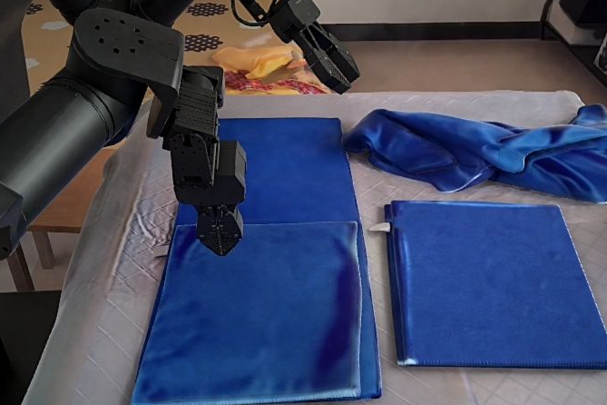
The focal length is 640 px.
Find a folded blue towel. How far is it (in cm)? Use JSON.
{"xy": [447, 256], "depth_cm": 94.2}
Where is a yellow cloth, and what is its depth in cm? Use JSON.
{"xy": [227, 57], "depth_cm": 248.1}
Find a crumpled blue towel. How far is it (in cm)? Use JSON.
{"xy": [588, 155], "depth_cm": 113.7}
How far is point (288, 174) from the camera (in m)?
1.13
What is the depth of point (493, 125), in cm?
116.3
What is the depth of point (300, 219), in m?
1.02
